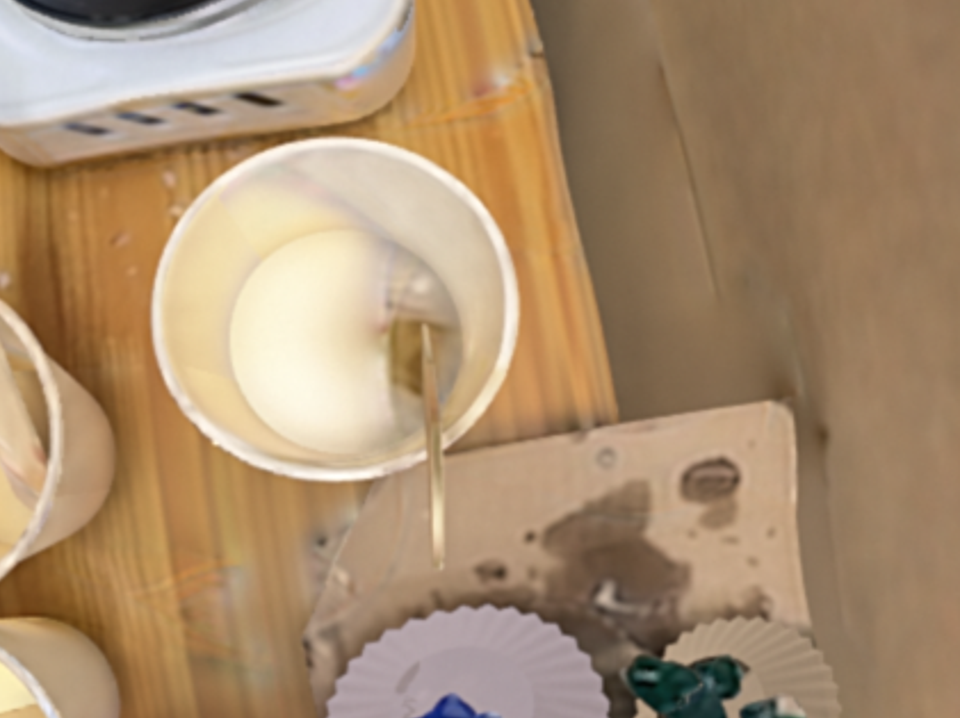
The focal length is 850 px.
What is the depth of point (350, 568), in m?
0.26
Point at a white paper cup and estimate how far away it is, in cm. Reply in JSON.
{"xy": [352, 247], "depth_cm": 24.3}
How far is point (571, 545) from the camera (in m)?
0.27
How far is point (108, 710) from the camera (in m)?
0.23
